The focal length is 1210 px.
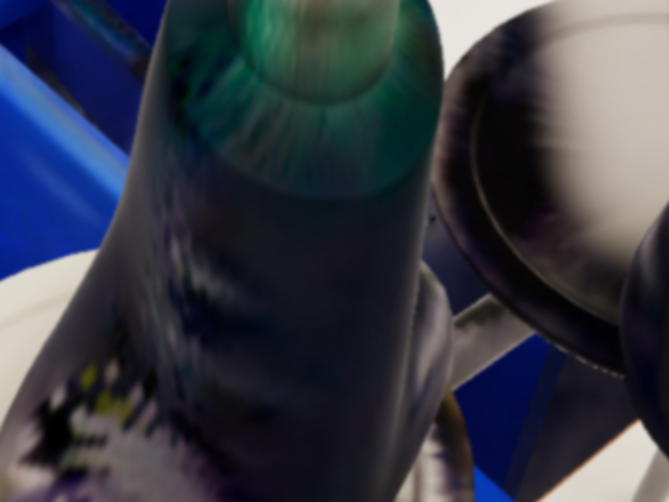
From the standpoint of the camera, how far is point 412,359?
9.27 inches

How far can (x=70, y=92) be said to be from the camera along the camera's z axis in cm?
187.4

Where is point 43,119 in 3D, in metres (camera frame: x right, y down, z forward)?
(-0.242, -0.110, 0.994)

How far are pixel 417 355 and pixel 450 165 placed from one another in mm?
65

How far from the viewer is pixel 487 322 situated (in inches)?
11.52

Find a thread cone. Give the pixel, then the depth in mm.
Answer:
(258, 355), 179 mm

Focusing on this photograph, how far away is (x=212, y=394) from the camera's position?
0.189 metres

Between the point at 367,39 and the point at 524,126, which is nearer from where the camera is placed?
the point at 367,39

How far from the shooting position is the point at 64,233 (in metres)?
1.066

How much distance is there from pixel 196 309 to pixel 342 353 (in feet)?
0.074

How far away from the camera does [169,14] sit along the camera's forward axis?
169 millimetres

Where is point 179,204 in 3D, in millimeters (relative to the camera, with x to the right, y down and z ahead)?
(-22, -7, 171)

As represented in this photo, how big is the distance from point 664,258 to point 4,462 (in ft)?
0.442

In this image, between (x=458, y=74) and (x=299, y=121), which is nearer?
(x=299, y=121)

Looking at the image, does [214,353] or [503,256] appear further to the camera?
[503,256]

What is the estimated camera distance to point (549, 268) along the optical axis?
277mm

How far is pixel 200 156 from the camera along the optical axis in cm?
16.2

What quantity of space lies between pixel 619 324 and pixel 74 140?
77.3cm
